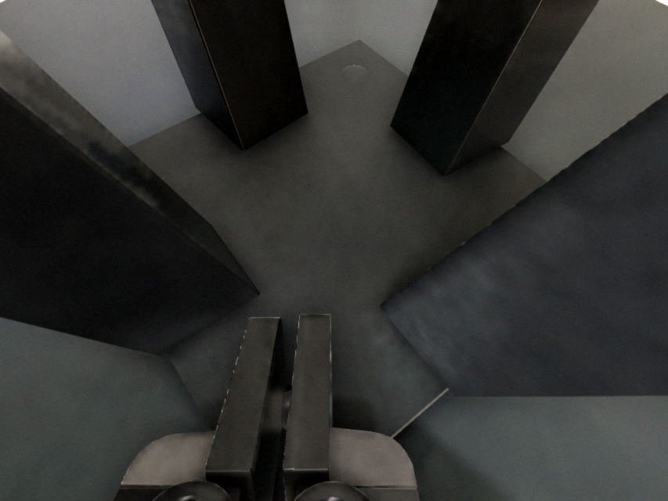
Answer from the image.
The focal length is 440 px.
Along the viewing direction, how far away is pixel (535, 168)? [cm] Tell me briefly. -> It's 16.3 cm away.
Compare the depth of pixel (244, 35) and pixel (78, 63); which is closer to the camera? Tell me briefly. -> Pixel (244, 35).
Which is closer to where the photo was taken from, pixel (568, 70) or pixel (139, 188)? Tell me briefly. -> Pixel (139, 188) is closest.
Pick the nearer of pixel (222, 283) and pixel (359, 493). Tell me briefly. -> It's pixel (359, 493).
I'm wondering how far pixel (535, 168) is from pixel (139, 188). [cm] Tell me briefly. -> roughly 14.1 cm
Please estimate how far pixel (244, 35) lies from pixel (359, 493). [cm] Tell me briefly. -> Straight line: 12.2 cm.
